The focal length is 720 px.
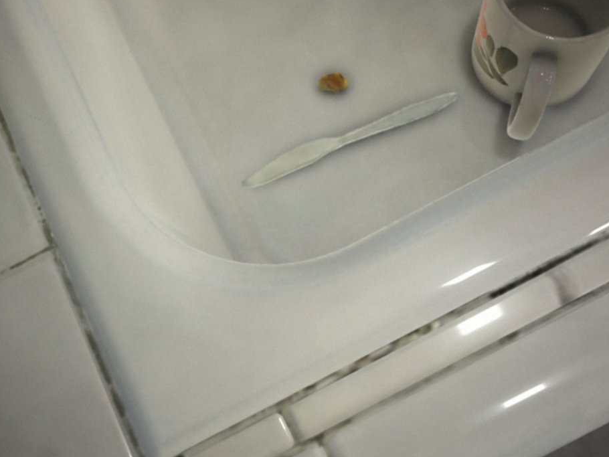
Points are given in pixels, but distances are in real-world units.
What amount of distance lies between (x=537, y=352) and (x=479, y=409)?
0.03 metres

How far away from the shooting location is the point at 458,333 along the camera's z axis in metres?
0.26

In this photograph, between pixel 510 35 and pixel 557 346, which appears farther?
pixel 510 35

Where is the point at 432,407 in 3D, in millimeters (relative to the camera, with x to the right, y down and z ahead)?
(46, 64, 256)

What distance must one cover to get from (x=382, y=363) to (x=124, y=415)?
0.10 metres

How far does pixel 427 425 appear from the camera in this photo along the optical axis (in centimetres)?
25.5

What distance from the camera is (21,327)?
280mm

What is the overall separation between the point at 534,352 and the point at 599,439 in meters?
0.96

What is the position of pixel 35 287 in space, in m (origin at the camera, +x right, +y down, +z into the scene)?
(-0.106, 0.023, 0.283)

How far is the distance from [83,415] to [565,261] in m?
0.19

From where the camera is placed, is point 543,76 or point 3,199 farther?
point 543,76

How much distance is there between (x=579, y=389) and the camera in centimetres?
25.1

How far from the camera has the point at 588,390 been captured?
251 millimetres

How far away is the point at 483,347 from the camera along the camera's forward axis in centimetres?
26.0

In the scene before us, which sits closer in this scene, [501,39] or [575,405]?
[575,405]

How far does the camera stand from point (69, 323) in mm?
278

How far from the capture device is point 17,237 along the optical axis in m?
0.29
